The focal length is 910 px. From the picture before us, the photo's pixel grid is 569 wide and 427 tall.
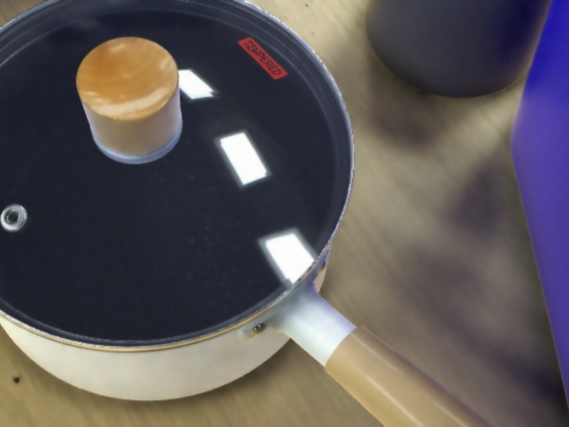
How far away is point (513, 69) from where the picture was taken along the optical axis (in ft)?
1.54

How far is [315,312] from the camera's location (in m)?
0.34

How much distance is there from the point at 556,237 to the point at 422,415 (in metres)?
0.12

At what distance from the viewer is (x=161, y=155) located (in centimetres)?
33.8

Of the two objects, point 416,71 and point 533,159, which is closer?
point 533,159

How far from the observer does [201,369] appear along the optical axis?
36.3 centimetres

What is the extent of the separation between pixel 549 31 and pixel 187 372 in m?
0.20

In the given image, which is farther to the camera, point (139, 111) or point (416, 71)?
point (416, 71)

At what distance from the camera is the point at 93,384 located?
37.7 cm

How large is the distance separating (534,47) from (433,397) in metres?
0.23

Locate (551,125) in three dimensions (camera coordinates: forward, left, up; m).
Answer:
(0.382, -0.112, 0.037)

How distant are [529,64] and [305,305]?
0.722 feet

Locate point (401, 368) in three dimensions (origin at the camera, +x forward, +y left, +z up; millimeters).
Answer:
(324, -42, -55)

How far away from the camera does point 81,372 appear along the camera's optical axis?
0.36 m

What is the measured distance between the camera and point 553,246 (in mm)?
395

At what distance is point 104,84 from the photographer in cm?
31.5

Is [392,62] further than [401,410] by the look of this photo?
Yes
